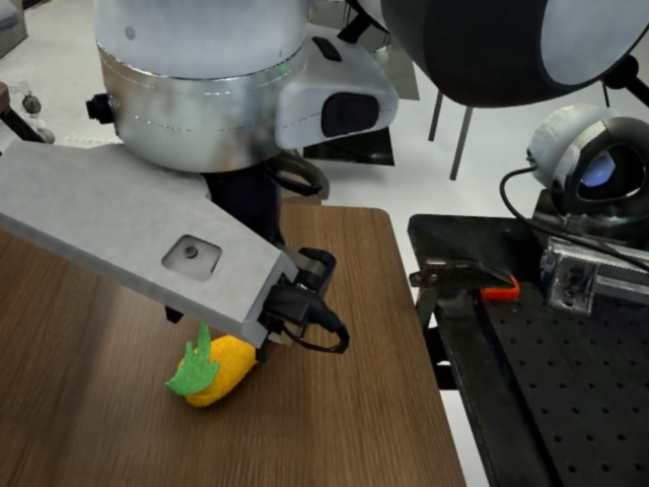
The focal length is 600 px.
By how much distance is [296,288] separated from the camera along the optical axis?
0.232 m

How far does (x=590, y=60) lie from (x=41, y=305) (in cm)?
49.1

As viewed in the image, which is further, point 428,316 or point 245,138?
point 428,316

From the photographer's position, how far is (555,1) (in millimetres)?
167

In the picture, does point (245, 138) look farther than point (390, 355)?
No

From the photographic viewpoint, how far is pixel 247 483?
16.02 inches

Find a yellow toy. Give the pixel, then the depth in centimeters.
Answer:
(208, 368), 41.7 centimeters

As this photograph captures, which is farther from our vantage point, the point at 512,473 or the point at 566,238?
the point at 566,238

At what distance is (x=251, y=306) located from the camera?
0.222 meters

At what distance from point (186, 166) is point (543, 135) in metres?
0.481

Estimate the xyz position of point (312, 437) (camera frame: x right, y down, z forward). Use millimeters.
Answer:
(-9, 143, 442)

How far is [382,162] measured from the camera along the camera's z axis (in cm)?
215.0

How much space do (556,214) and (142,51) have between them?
0.524 meters

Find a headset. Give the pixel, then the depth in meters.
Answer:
(592, 180), 0.614 meters

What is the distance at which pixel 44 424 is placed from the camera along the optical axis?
0.431m

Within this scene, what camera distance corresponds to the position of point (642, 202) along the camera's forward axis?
1.978 ft

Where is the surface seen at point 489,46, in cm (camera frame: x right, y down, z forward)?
(5.0, -6.0, 18.0)

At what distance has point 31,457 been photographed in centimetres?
40.9

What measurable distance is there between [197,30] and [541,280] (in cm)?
50.1
